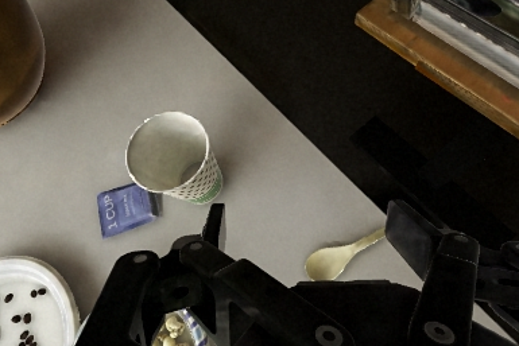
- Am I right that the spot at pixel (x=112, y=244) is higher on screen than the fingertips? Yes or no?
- No.
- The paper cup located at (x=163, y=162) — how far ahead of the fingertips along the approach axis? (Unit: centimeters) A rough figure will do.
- 20 centimeters in the pointing direction.
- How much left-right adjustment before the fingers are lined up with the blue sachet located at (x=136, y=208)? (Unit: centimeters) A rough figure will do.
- 18 centimeters to the left, approximately.
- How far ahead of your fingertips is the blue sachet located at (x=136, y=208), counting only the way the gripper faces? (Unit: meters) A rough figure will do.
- About 0.21 meters along the axis.
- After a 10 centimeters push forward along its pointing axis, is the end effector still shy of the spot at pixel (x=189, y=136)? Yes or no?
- Yes
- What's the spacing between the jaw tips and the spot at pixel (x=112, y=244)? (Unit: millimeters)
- The gap is 321 millimeters.
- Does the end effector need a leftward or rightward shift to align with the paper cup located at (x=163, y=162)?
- Left, no doubt.
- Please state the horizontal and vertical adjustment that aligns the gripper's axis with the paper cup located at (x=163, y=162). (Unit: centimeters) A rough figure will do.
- Shift 13 centimeters to the left and 4 centimeters down.
